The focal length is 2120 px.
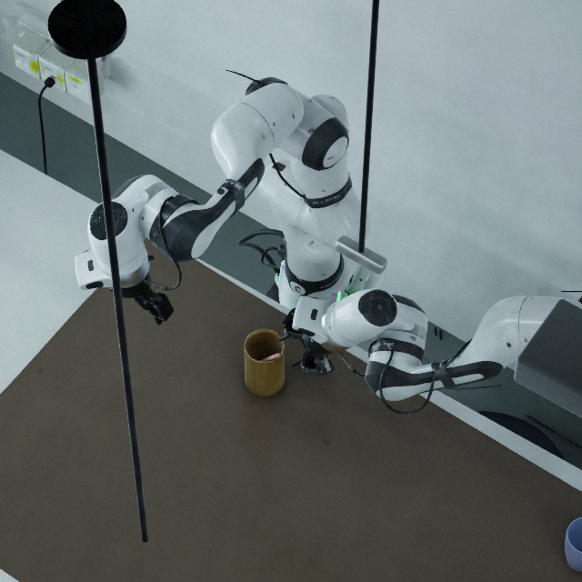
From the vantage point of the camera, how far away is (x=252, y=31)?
190.87 inches

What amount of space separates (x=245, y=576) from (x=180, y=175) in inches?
67.15

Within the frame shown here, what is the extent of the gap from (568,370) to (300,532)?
2061 mm

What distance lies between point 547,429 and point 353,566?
116.6cm

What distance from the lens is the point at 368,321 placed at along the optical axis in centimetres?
377.4

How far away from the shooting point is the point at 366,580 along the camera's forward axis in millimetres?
4067

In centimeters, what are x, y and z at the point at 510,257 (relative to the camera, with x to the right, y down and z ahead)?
(50.4, -7.6, 486.6)

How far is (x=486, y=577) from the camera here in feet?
13.358

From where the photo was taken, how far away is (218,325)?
172.73 inches

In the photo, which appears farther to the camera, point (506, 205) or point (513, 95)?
point (506, 205)

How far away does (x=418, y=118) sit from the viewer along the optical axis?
4693 millimetres

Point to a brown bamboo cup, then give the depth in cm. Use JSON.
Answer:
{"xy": [255, 348], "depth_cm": 426.9}

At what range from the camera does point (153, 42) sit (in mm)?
5144

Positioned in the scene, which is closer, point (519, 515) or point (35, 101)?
point (519, 515)

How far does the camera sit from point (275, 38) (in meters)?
4.811

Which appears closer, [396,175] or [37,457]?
[37,457]

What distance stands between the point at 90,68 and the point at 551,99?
2.284 metres

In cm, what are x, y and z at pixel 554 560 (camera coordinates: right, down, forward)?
(50.7, 51.9, 408.2)
